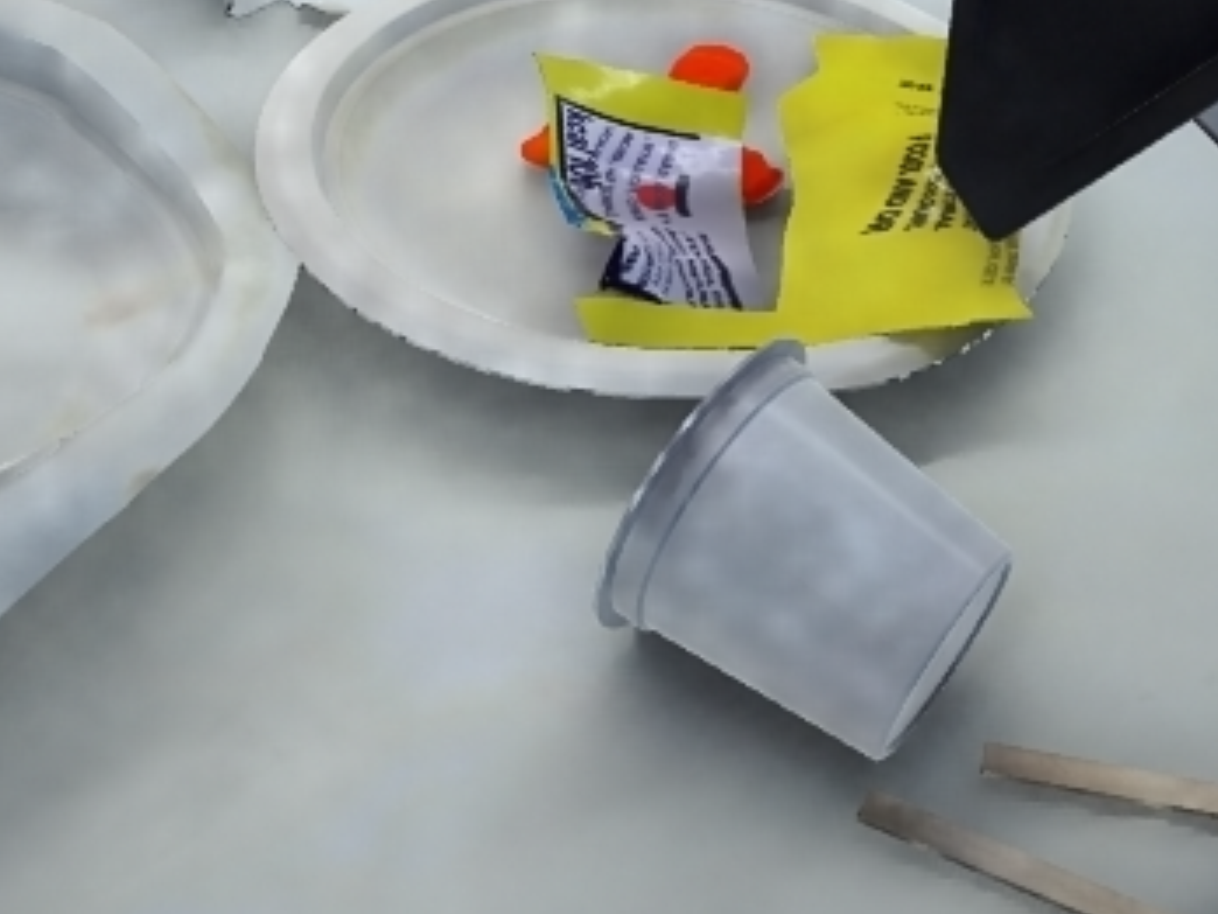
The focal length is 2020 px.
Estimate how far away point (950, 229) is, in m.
0.356
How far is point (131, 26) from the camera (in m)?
0.427
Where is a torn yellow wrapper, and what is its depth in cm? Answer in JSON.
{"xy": [610, 159], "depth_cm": 37.7}
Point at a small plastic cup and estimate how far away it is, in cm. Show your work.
Location: (761, 530)
Endpoints: (735, 678), (883, 441)
Size in pixels = sqrt((883 - 735)**2 + (678 - 441)**2) = 279 px
Actual size ~ 3.8 cm
Depth = focal length * actual size / size in pixels = 2020 * 3.8 / 279 = 27.5 cm
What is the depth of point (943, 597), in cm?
26.8
